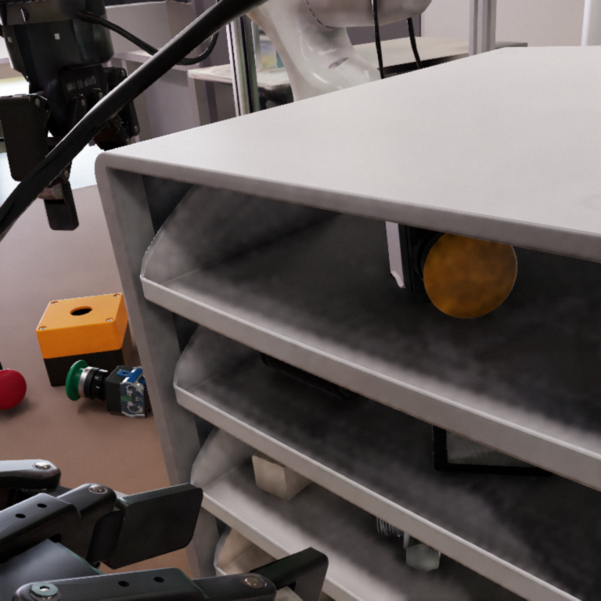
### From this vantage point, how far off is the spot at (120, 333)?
About 71.9 centimeters.

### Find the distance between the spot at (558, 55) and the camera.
About 47.7 centimeters.

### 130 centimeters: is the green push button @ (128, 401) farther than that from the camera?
No.

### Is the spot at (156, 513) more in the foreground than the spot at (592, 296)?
Yes.

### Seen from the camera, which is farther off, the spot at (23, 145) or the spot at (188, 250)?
The spot at (23, 145).

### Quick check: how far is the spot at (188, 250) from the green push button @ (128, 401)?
About 31.2 centimeters.

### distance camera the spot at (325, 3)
About 77.2 centimeters.

